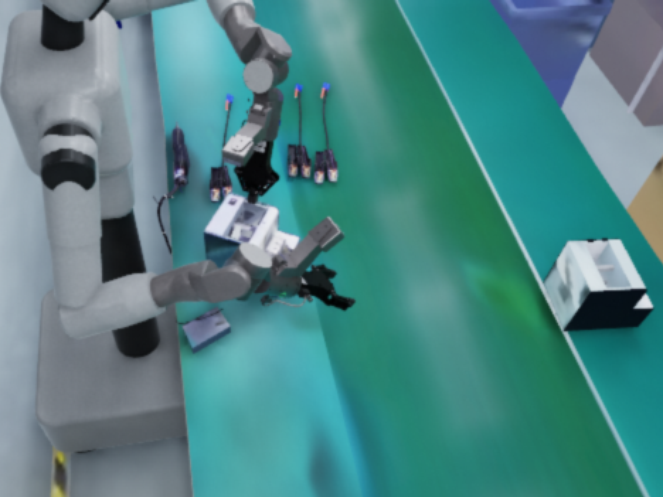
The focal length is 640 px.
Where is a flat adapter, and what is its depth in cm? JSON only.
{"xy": [206, 326], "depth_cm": 133.2}
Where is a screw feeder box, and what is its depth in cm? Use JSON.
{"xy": [590, 276], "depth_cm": 129.0}
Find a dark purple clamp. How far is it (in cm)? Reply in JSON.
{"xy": [220, 183], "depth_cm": 159.5}
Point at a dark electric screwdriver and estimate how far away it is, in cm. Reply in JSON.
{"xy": [179, 180], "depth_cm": 157.5}
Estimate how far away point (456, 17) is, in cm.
214.2
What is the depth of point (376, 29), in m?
2.08
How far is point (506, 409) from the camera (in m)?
1.28
